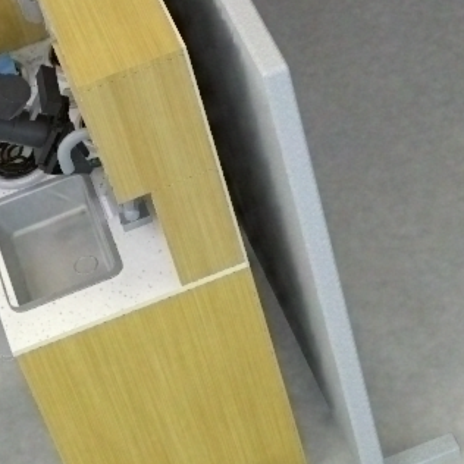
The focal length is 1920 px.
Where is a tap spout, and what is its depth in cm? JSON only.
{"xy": [63, 151], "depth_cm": 297.1}
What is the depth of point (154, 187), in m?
2.809
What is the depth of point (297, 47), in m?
4.209
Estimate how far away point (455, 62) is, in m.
4.075
